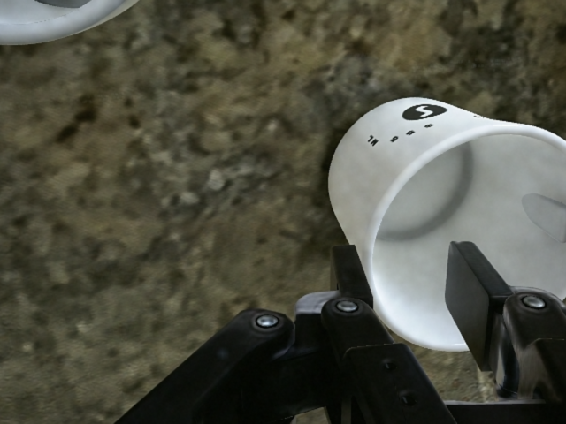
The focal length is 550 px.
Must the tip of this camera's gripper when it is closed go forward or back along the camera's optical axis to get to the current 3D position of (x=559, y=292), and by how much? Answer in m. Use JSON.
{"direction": "forward", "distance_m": 0.054}

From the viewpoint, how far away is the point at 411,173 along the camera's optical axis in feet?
0.622

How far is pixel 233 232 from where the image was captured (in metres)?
0.287

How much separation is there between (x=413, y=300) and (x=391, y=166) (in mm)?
71

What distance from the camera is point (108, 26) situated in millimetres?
239

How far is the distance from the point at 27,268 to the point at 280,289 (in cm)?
13.0

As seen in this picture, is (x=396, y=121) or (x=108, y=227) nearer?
(x=396, y=121)

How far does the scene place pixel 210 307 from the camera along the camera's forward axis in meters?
0.302

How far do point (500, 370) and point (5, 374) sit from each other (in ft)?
0.872

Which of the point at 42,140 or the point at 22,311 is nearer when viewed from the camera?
the point at 42,140

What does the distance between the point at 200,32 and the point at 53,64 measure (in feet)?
0.214

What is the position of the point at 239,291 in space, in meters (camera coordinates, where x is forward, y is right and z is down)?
(0.301, -0.024, 0.044)

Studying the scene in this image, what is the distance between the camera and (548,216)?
0.755 feet

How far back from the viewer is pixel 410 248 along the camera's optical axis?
28.8 cm

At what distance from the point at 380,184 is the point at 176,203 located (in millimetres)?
116

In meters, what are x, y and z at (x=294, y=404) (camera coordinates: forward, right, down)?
(0.119, 0.003, 0.041)

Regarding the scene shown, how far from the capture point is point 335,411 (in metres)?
0.124

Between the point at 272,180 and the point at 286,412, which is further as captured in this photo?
the point at 272,180

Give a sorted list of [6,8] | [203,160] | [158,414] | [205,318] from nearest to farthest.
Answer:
[158,414] → [6,8] → [203,160] → [205,318]

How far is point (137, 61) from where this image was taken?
0.808 ft

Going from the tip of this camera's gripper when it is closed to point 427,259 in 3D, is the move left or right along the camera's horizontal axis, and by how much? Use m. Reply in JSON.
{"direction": "right", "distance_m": 0.037}

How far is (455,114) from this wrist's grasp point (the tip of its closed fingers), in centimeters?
8.4

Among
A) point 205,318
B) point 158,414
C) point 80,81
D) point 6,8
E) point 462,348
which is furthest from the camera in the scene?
point 205,318

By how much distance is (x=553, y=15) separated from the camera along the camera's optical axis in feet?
0.886

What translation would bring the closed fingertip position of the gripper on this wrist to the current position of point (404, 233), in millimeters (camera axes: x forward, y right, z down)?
(127, 29, -6)

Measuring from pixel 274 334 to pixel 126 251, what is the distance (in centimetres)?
18.6

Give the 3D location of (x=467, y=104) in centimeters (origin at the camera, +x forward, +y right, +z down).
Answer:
(28.1, 9.4, -5.5)
